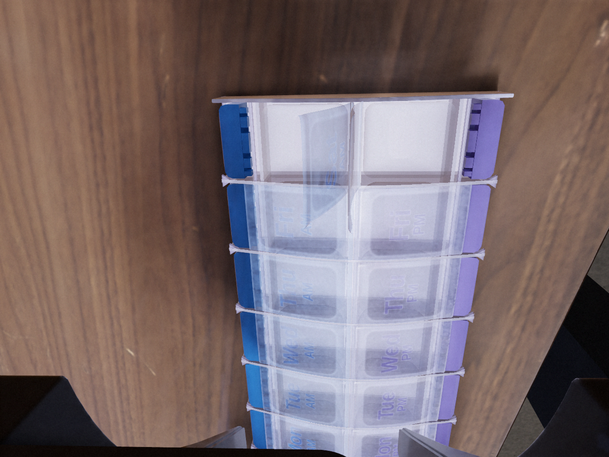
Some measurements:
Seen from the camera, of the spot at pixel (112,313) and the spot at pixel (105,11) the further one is the spot at pixel (112,313).
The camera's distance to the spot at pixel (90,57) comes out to 16.5 centimeters.
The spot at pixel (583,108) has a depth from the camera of 15.4 centimeters.
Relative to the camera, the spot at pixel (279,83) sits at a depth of 16.1 centimeters.
